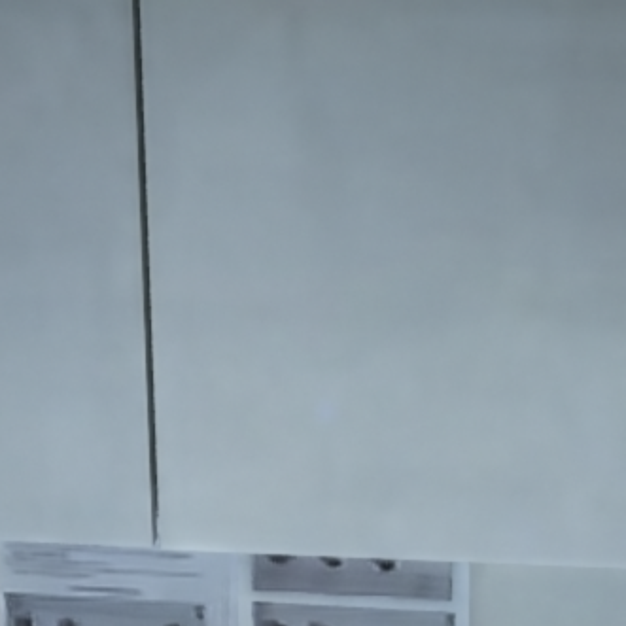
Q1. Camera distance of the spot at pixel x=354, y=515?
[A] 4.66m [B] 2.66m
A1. B

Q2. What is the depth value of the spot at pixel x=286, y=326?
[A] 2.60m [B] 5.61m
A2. A

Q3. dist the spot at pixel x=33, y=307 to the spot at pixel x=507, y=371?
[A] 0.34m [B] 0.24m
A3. A

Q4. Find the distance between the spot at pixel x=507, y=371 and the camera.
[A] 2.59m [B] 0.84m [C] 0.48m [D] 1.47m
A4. A

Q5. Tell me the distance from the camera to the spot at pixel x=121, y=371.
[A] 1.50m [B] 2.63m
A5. B

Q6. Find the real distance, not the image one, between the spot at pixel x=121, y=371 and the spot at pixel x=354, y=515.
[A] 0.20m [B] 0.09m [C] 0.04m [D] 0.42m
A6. A

